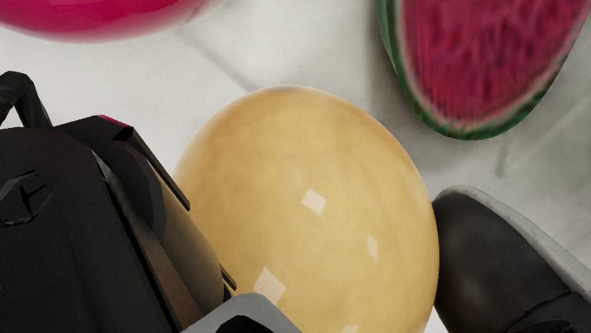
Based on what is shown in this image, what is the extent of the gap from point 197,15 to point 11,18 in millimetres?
37

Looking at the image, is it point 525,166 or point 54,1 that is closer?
point 54,1

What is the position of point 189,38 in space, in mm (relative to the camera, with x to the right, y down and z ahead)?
(-34, -41, 138)

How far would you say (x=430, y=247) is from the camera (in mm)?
89

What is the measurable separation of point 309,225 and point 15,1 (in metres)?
0.065

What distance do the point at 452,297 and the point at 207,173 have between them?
60mm

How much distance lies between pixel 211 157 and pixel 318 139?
2.1 cm

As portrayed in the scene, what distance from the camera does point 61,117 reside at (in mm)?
146

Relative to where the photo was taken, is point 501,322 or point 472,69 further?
point 472,69

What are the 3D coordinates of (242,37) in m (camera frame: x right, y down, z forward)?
(-0.017, -0.041, 0.138)

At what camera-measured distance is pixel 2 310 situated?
1.8 centimetres

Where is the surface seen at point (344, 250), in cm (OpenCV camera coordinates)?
(0.9, 1.5, 7.6)

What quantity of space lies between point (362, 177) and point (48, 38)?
6.9cm

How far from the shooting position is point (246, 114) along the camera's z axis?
85mm

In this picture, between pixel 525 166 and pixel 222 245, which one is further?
pixel 525 166

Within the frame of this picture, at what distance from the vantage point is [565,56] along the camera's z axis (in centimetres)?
11.9

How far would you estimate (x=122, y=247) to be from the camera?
0.020 meters

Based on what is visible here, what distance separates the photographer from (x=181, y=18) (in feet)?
0.312

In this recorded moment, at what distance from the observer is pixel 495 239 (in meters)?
0.093

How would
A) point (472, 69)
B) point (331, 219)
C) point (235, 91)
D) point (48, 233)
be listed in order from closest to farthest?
point (48, 233) < point (331, 219) < point (472, 69) < point (235, 91)

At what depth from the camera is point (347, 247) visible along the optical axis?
0.076 meters

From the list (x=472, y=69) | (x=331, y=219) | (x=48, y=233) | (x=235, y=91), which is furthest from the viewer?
(x=235, y=91)

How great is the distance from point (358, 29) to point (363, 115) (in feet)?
0.183
